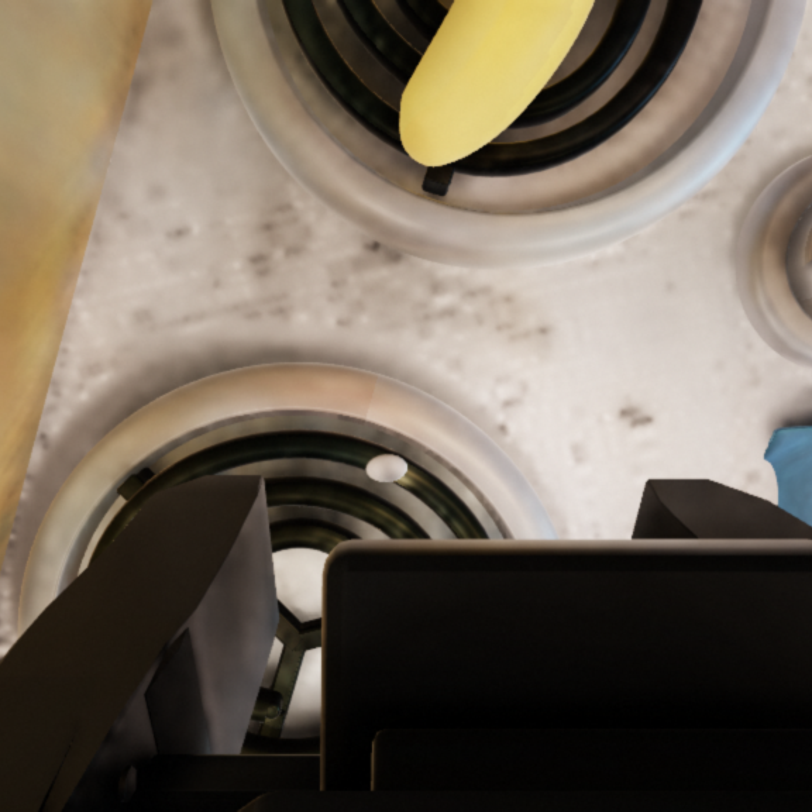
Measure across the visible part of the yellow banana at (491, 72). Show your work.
Physical span ~ 2.1 cm
Edge pixels: (432, 39), (534, 97)
Apparent span = sqrt((534 - 432)**2 + (97 - 39)**2) = 117 px
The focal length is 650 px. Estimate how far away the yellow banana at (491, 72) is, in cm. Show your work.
Depth = focal length * physical span / apparent span = 650 * 2.1 / 117 = 11.7 cm
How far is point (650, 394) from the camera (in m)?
0.161
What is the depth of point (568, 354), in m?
0.160
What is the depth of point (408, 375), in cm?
16.0
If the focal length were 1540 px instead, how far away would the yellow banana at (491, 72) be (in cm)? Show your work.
Depth = focal length * physical span / apparent span = 1540 * 2.1 / 117 = 27.6 cm
